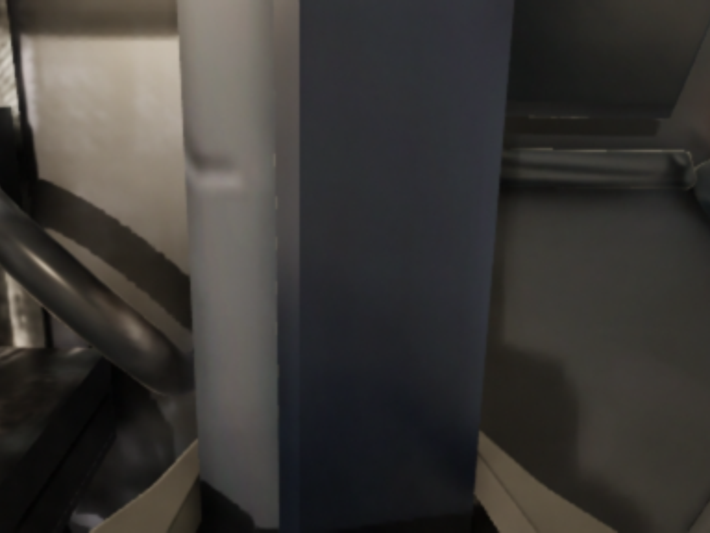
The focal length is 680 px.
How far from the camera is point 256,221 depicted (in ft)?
0.361

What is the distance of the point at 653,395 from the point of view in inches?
19.49

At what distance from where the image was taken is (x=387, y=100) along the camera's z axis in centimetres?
10.8

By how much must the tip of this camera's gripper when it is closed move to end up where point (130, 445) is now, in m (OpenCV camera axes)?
(-0.102, 0.042, 0.155)

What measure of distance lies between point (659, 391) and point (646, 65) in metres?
0.232

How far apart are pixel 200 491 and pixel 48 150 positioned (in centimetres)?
19.9

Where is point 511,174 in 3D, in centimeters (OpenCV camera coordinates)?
(12.7, -7.4, 56.1)

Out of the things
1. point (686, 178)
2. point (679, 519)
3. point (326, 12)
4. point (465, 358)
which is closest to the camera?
point (326, 12)

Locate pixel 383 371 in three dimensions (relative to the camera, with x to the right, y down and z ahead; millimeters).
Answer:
(5, 19, 121)

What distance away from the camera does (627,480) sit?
1.529 feet

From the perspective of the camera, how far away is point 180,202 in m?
0.281

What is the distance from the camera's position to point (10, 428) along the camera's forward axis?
0.222 meters

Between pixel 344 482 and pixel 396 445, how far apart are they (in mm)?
12

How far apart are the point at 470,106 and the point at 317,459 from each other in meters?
0.066

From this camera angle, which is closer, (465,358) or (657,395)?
(465,358)

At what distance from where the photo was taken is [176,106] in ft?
0.886

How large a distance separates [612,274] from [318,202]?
1.571 feet

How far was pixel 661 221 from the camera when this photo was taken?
0.565 meters

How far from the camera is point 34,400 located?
0.241 meters

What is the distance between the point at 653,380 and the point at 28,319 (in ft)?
1.372

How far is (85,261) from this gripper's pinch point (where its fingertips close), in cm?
17.7

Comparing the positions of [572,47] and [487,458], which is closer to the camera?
[487,458]

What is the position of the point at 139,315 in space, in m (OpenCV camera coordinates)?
(-0.070, 0.016, 0.217)

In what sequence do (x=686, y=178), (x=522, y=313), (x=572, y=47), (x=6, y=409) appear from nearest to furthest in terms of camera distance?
(x=6, y=409), (x=572, y=47), (x=522, y=313), (x=686, y=178)

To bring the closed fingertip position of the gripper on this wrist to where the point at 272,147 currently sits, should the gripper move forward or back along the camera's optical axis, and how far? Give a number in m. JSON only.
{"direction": "back", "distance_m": 0.050}

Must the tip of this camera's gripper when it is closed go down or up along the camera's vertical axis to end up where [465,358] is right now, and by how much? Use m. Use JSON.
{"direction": "up", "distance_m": 0.024}

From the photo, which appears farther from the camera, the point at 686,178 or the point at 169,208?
the point at 686,178
